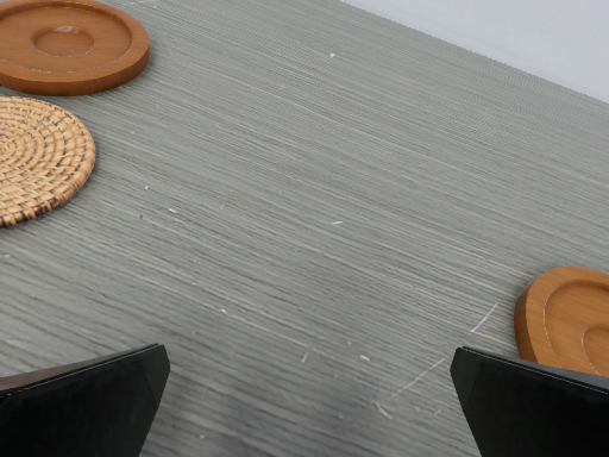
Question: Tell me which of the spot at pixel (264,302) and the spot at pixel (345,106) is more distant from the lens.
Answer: The spot at pixel (345,106).

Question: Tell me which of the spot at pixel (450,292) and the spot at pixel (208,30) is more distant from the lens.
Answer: The spot at pixel (208,30).

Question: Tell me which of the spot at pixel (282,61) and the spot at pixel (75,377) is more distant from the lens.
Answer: The spot at pixel (282,61).

